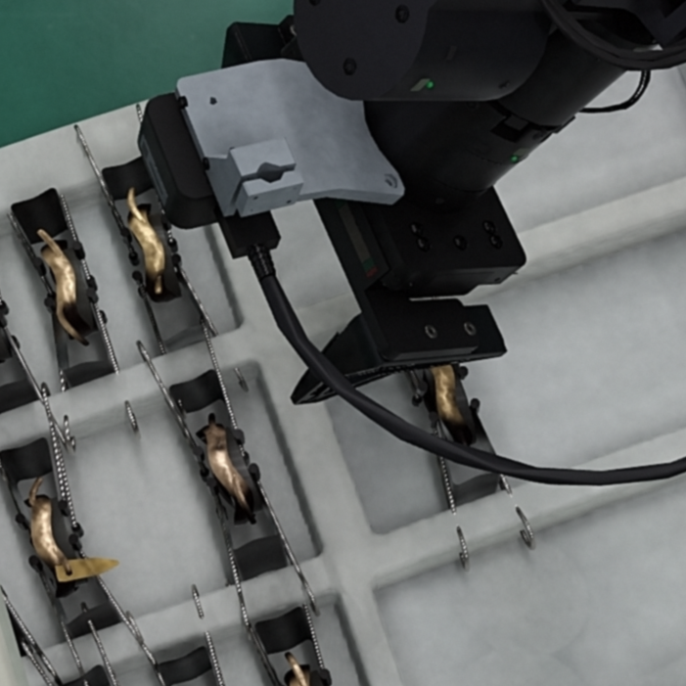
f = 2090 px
From the viewpoint of this photo, pixel (551, 349) is 890 mm away.
The depth of pixel (6, 576) is 864 mm.
Pixel (39, 473) appears at a camera distance of 873 mm.
The depth gap between pixel (466, 310) and the farther pixel (311, 217) is 146 mm.
Pixel (105, 195) sits 899 mm from the camera.
The distance between the camera and pixel (39, 112) comes out to 954 mm.
